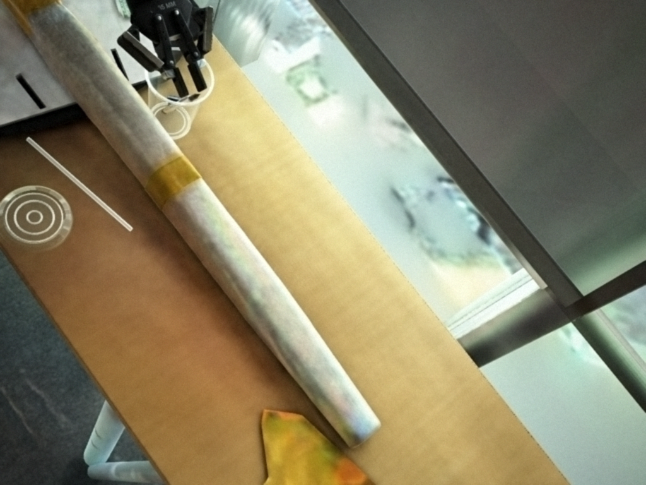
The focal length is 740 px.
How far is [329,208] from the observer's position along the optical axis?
3.749ft

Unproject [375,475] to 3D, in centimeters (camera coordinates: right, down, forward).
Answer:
(7.1, 31.3, 100.1)

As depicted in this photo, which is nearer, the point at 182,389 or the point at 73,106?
the point at 182,389

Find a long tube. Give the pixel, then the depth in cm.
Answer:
(319, 379), 98.1 cm

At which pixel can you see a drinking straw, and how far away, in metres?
(63, 171), 1.028 metres

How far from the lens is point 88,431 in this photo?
156.7cm

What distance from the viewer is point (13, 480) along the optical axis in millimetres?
1489

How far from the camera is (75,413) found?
1573 mm

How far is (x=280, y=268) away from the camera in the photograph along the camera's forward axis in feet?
3.537

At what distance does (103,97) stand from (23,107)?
0.384 ft

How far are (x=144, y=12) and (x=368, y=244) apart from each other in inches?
18.15

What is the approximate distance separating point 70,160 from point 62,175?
0.087 feet

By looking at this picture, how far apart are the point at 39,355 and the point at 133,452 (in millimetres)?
289

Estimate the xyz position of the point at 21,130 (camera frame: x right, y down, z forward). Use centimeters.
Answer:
(-41.8, -15.6, 103.4)

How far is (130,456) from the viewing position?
1573 millimetres

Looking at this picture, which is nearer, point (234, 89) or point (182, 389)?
point (182, 389)

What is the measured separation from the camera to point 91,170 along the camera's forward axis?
1047mm

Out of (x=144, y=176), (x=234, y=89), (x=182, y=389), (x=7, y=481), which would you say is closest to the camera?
(x=182, y=389)

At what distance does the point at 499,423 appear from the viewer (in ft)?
3.573
